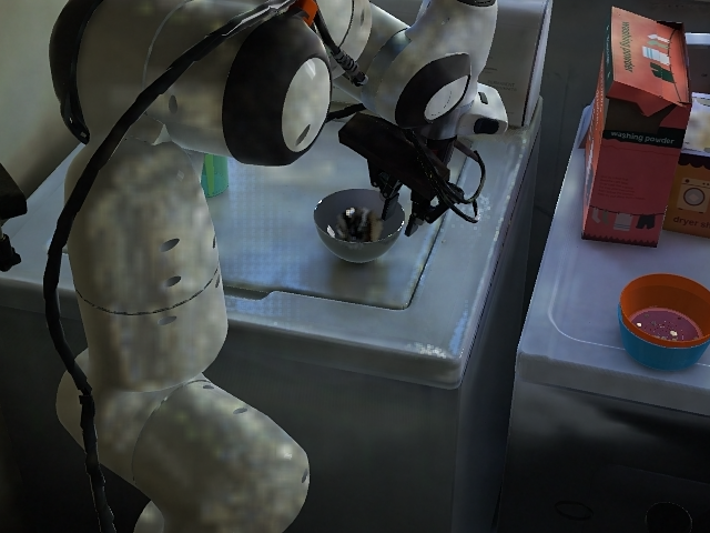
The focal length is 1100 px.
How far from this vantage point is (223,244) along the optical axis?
1.506 metres

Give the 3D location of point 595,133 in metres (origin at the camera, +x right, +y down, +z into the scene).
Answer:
(0.337, -0.186, 1.537)

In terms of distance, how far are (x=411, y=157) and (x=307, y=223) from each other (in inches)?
13.61

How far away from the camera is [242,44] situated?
745 mm

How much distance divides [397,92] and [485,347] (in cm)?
54.9

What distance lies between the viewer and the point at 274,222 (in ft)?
5.062

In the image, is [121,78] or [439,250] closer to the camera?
[121,78]

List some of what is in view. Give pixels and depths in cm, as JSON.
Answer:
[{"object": "blue bowl", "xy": [649, 358], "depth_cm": 129.1}, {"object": "silver metal bowl", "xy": [352, 231], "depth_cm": 151.1}, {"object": "detergent box", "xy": [641, 137], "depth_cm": 140.4}, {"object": "orange bowl", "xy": [699, 303], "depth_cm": 133.5}]

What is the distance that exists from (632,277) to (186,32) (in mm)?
860

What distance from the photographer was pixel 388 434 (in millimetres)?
1429

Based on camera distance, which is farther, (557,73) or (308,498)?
(557,73)

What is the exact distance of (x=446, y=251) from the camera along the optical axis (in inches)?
58.96

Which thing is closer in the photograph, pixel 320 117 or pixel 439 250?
pixel 320 117

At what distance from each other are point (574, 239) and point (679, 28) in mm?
333

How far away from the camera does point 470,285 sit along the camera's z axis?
1.435 metres

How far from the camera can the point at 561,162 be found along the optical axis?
6.944 ft

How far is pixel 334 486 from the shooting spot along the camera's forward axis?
152.2cm

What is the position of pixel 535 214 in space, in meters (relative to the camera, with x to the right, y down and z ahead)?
(0.363, -0.104, 2.207)
